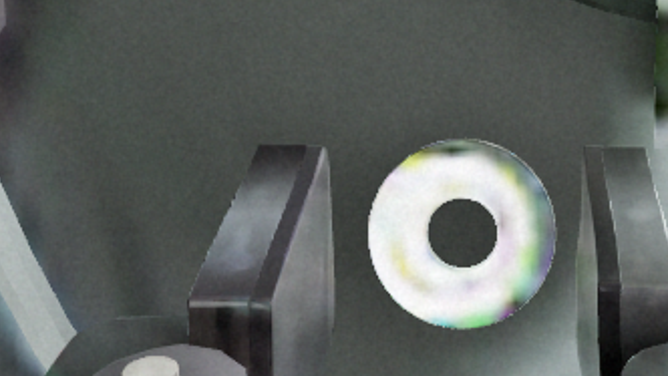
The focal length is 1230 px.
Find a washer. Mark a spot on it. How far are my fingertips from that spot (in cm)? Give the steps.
Where the fingertips would meet: at (462, 217), depth ≈ 13.9 cm
Washer: at (524, 198), depth ≈ 14.8 cm
Forward = object depth - fingertip depth = 14.8 - 13.9 = 0.9 cm
Right of the fingertips ≈ 0.7 cm
Down from the fingertips ≈ -0.1 cm
Distance = √(forward² + right² + down²) = √(0.9² + 0.7² + (-0.1)²) = 1.1 cm
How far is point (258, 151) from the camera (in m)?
0.13
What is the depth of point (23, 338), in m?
0.15
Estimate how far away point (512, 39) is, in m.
0.15
